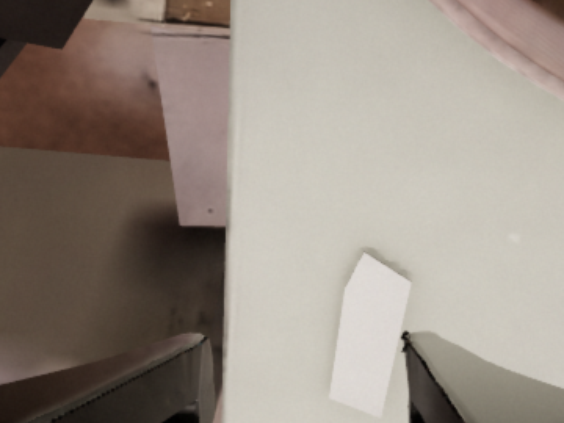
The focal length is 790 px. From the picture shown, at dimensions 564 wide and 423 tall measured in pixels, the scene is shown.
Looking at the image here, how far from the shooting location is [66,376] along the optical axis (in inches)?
3.70

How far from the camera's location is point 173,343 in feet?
0.395

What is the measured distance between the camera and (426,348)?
0.364 feet

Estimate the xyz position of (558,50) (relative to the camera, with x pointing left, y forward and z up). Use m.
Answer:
(-0.048, 0.131, 0.028)

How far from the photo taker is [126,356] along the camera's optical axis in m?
0.109

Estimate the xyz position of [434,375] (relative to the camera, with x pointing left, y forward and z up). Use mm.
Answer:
(-18, 93, -19)

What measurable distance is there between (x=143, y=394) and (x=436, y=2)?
0.071 metres

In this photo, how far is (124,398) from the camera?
0.092 metres

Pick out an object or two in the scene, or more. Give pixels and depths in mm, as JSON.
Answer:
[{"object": "small flat strip", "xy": [383, 289], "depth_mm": 199}]

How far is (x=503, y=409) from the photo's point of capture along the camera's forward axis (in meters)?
0.072

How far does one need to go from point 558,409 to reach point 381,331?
0.136 metres

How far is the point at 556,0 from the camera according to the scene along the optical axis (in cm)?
14.6

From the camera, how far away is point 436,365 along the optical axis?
3.82 inches
